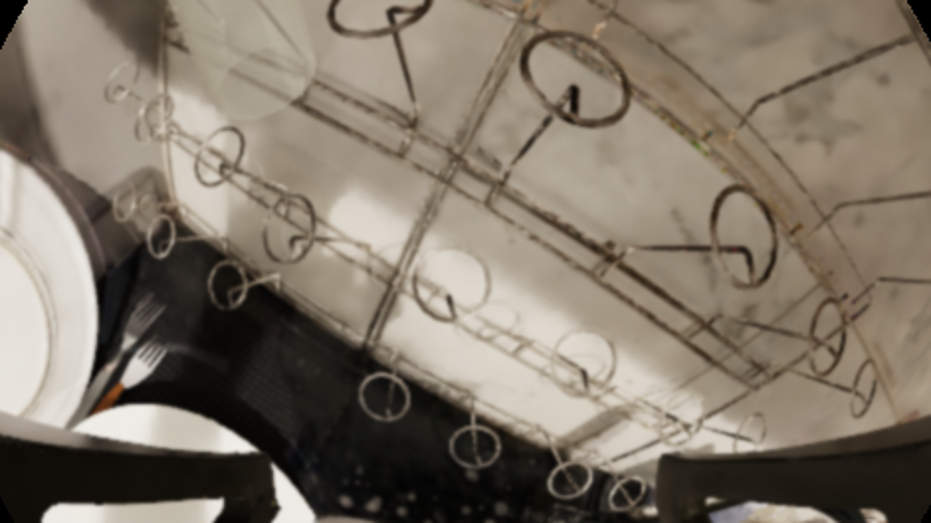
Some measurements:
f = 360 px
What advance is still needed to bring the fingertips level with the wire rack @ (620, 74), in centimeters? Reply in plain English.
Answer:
The axial distance from the jaws to the wire rack @ (620, 74) is 2.4 cm.
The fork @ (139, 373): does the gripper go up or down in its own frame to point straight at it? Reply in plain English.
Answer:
To aim directly at the fork @ (139, 373), the end effector must shift, in its own frame, down.
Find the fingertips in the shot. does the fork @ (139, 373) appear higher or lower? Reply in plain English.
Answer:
The fork @ (139, 373) is higher in the shot.
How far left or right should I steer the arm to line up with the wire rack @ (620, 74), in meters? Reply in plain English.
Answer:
For the fingers to line up with the wire rack @ (620, 74), the hand should shift 0.052 m right.
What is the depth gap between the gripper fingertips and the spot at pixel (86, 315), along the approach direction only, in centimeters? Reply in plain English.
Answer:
Projected onto the approach axis, the distance from the fingertips to the spot at pixel (86, 315) comes to 11.5 cm.
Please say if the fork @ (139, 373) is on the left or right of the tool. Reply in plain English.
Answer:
The side of the gripper that the fork @ (139, 373) is on is the left.
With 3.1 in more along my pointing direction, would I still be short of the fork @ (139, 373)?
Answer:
yes
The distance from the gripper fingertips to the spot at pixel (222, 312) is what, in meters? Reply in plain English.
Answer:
The spot at pixel (222, 312) sits 0.367 m from the gripper's fingertips.
